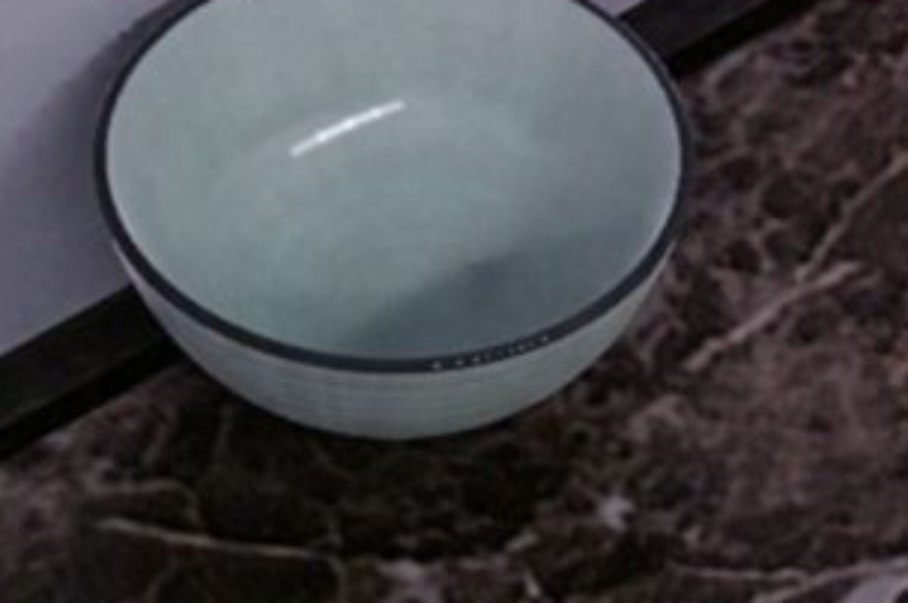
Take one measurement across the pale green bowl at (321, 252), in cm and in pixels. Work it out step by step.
True span ≈ 11.2 cm
Edges: (95, 197), (689, 197)
Span in the image = 689 - 95 = 594 px
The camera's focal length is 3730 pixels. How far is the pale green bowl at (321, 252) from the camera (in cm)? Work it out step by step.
Distance = focal length * true span / span in the image = 3730 * 11.2 / 594 = 70.3 cm
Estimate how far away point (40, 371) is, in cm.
77.8
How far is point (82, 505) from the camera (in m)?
0.727
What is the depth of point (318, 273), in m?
0.754
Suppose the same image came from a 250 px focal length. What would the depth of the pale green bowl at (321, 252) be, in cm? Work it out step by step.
Distance = focal length * true span / span in the image = 250 * 11.2 / 594 = 4.7 cm
